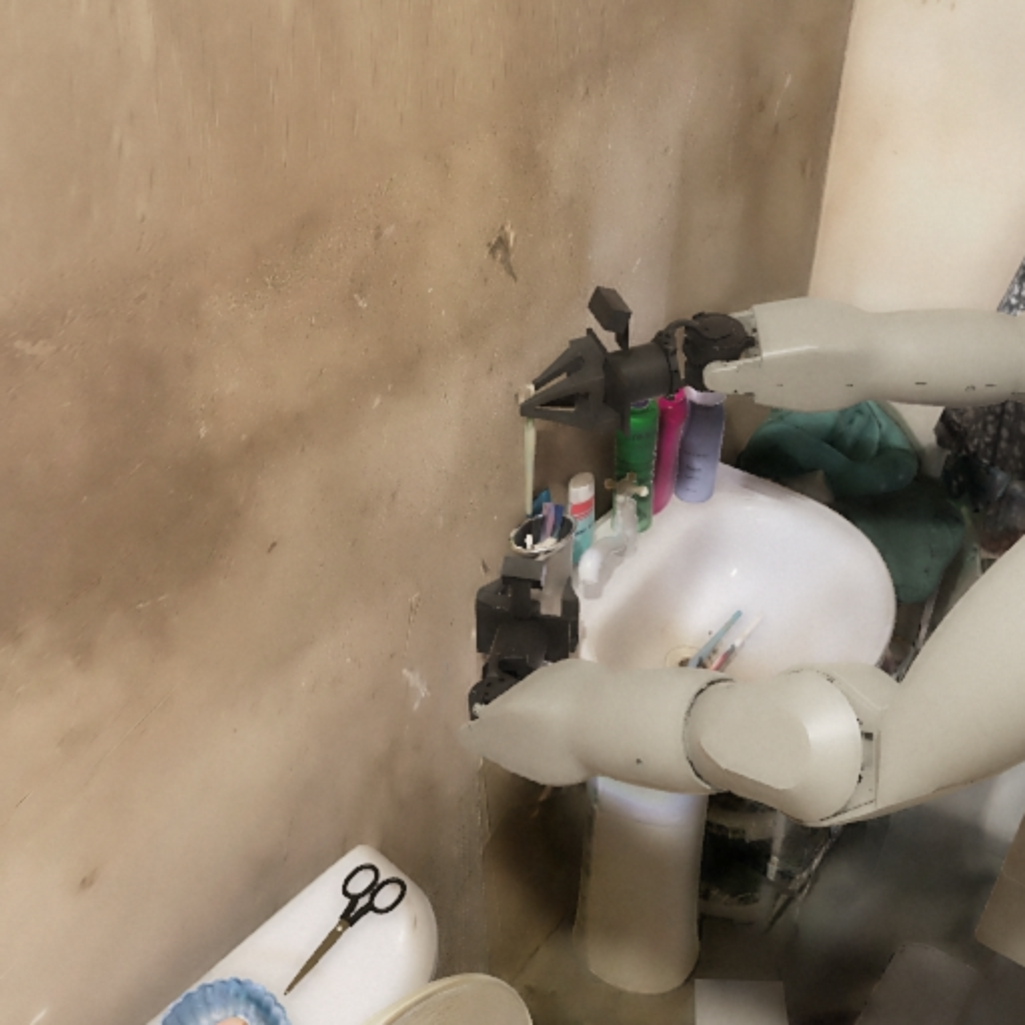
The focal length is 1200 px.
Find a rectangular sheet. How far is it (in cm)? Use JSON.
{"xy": [757, 1013], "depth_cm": 196.3}
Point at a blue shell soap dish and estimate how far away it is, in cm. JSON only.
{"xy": [227, 1003], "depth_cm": 106.1}
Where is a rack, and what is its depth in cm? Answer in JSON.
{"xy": [785, 871], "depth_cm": 204.8}
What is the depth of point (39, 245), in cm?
74.6
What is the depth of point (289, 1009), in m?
1.081
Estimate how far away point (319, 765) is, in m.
1.243
